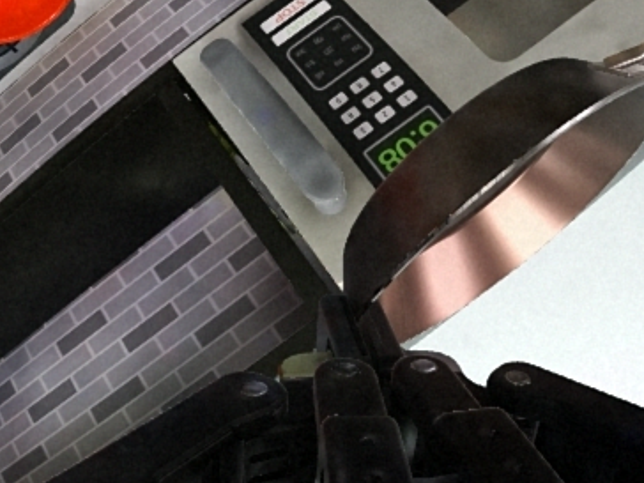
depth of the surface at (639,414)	0.116 m
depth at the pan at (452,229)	0.239 m
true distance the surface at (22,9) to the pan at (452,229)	0.374 m
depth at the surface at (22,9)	0.449 m
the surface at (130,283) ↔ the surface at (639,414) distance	0.387 m
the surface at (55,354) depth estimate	0.451 m
